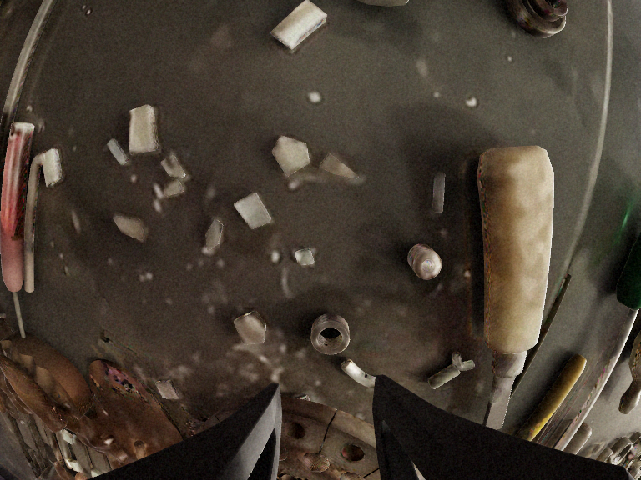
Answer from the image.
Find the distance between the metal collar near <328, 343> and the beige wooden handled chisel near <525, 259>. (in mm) A straight line from the metal collar near <328, 343> to the beige wooden handled chisel near <525, 259> would be 86 mm long.
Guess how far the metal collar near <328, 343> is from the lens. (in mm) The camera is separated from the metal collar near <328, 343> by 131 mm.
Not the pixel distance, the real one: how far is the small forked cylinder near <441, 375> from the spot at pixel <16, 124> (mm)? The small forked cylinder near <441, 375> and the spot at pixel <16, 124> sit about 245 mm from each other.
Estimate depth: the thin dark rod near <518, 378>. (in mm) Along the camera's viewing axis, the thin dark rod near <518, 378> is 140 mm out.
